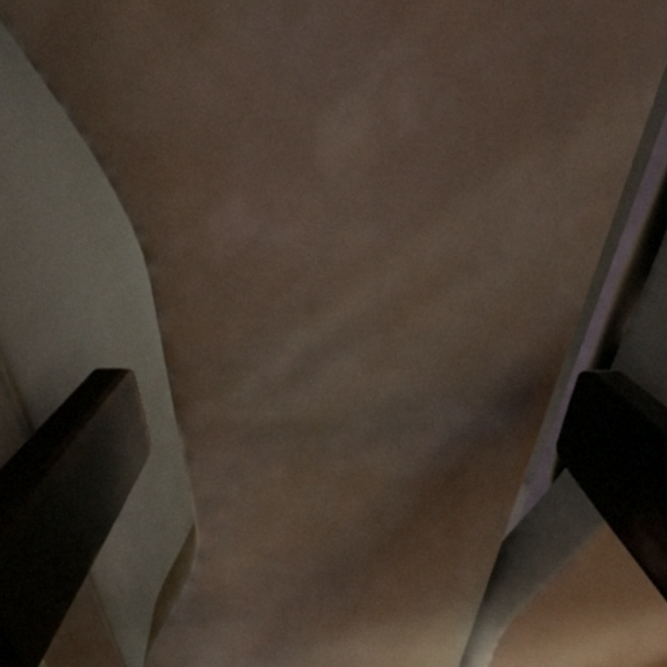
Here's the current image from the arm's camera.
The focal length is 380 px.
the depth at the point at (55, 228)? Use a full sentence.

The point at (55, 228) sits 73 millimeters from the camera.

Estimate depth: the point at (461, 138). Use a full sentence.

In this image, the depth of the point at (461, 138) is roughly 54 millimeters.

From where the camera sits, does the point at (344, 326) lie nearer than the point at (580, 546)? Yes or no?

yes

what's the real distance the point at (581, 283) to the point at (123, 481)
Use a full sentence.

The vector from the point at (581, 283) to the point at (123, 481) has a length of 92 millimeters.

